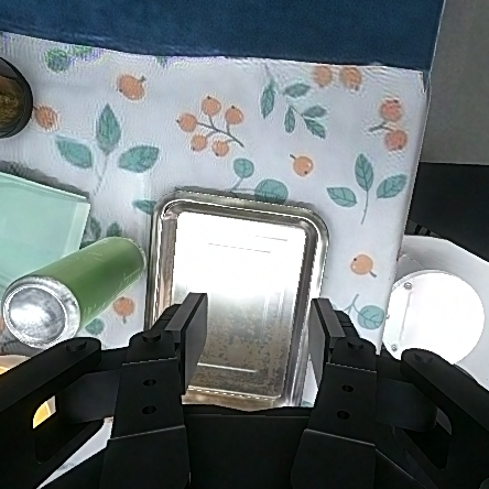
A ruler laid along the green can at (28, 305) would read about 13.9 centimetres.
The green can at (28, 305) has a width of 5.8 centimetres.
